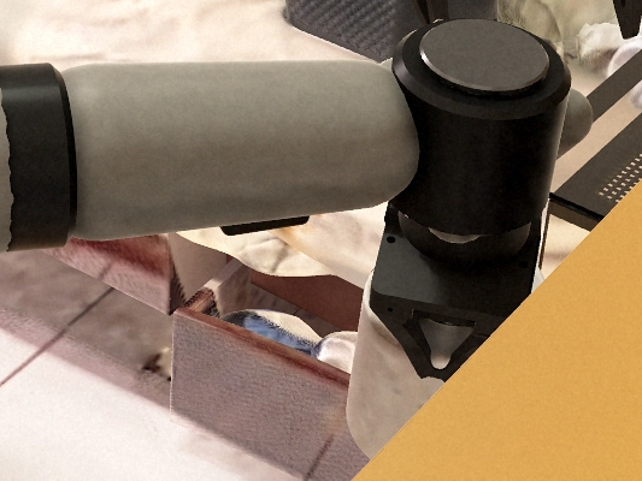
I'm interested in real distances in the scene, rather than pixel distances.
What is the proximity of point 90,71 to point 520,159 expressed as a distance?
0.501ft

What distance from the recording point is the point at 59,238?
0.740 metres

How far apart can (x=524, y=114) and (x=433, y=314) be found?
203mm

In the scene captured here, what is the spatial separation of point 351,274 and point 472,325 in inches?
52.16

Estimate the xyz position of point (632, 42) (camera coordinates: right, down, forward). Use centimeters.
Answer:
(30.3, -19.2, 212.6)

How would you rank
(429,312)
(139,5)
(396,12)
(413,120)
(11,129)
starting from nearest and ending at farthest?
(11,129) → (413,120) → (429,312) → (396,12) → (139,5)

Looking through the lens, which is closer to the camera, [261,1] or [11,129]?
[11,129]

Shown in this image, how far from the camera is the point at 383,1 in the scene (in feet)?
6.982

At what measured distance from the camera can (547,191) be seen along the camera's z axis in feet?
2.606

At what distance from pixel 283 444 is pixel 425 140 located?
166.2 cm

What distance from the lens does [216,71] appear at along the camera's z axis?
75.2 centimetres

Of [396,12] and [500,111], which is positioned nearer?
[500,111]

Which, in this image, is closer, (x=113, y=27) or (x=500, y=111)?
(x=500, y=111)

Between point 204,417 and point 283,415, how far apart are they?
11.6 centimetres

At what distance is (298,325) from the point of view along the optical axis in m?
2.407

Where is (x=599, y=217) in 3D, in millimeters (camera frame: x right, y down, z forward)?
(148, -12, 1165)

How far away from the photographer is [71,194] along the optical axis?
727mm

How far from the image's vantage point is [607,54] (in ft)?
7.049

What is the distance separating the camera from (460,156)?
0.762m

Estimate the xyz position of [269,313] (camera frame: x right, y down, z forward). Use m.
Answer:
(-0.057, 0.080, 2.414)

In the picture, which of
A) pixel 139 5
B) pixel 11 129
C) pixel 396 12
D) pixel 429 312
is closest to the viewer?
pixel 11 129

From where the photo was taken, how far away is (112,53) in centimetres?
228.2

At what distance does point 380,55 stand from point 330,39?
0.194ft
